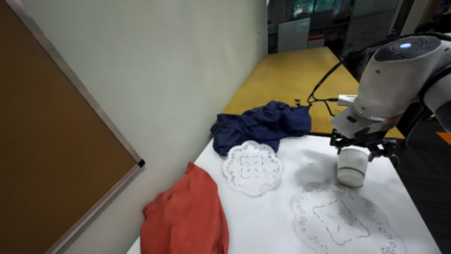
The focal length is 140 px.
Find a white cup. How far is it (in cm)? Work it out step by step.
Location: (348, 168)
Edges: (352, 149), (352, 188)
Apparent size = 188 - 149 = 39 px
Real size: about 13.1 cm
Depth = focal length * real size / apparent size = 140 * 13.1 / 39 = 47.0 cm
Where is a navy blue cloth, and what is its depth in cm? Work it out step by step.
Location: (237, 128)
Edges: (213, 135), (311, 122)
Apparent size = sqrt((311 - 213)^2 + (135 - 122)^2) = 99 px
Real size: about 49.9 cm
Depth = focal length * real size / apparent size = 140 * 49.9 / 99 = 70.6 cm
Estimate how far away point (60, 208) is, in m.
0.319
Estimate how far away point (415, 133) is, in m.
1.461
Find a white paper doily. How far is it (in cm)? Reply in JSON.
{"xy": [373, 246], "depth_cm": 35.4}
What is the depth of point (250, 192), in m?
0.525
